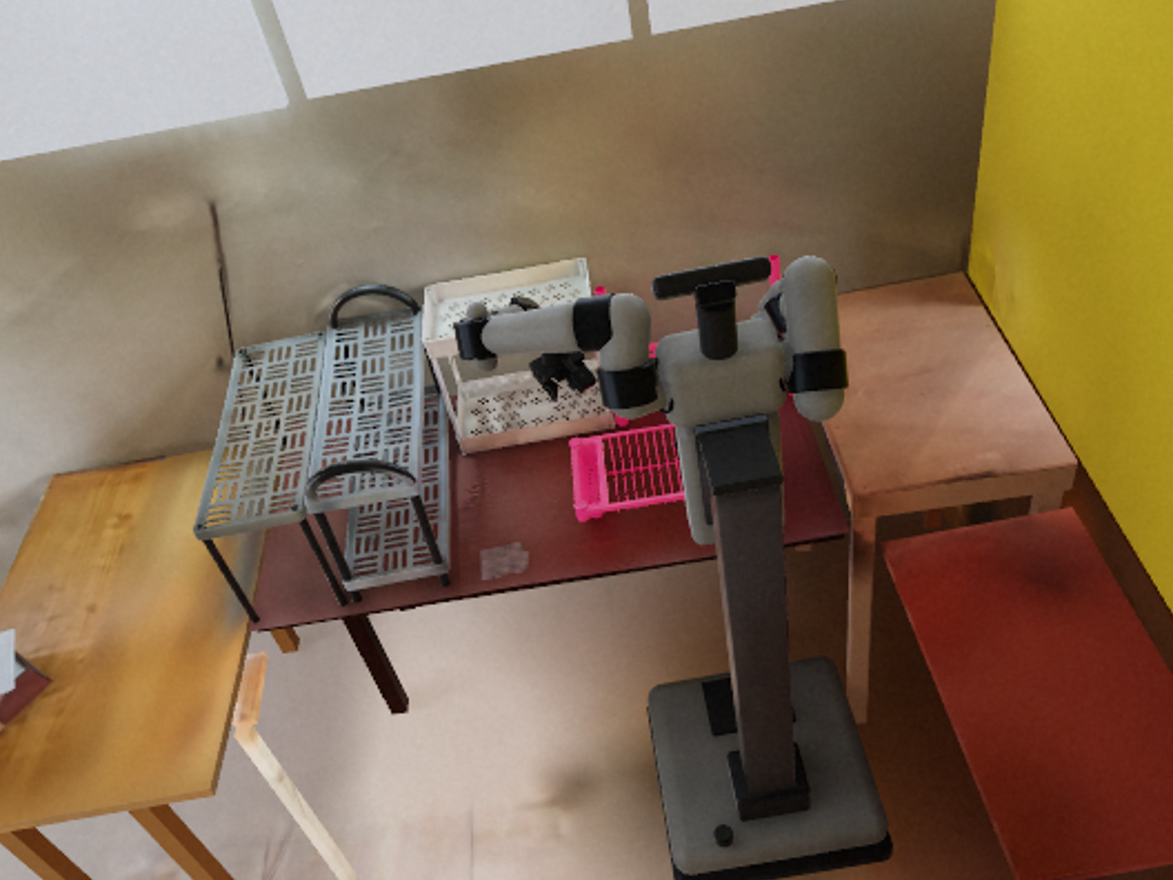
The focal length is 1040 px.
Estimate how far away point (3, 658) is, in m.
2.127
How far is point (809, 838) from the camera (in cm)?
223.9
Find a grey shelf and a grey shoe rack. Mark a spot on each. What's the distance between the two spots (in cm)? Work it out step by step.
Grey shelf: at (214, 476), depth ≈ 210.8 cm
Grey shoe rack: at (407, 476), depth ≈ 195.6 cm
Offset across the image ≈ 41.7 cm
Depth offset = 210.8 - 195.6 = 15.2 cm
Straight-line distance = √(offset across the image² + depth offset²) = √(41.7² + 15.2²) = 44.4 cm
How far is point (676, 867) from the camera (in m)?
2.320
